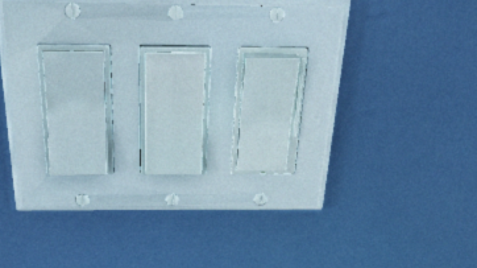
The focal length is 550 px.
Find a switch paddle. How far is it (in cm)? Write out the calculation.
Pixel: (86, 123)
Edge pixels: (73, 50), (77, 175)
Span in the image = sqrt((77 - 73)^2 + (175 - 50)^2) = 125 px
Physical span: about 6.2 cm
Depth = focal length * physical span / span in the image = 550 * 6.2 / 125 = 27.3 cm
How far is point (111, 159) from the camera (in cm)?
27.2
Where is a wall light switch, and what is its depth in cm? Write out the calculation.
Pixel: (290, 17)
Edge pixels: (4, 98), (335, 104)
Span in the image = sqrt((335 - 4)^2 + (104 - 98)^2) = 331 px
Physical span: about 15.9 cm
Depth = focal length * physical span / span in the image = 550 * 15.9 / 331 = 26.4 cm
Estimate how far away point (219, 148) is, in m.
0.274
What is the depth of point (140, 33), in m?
0.250
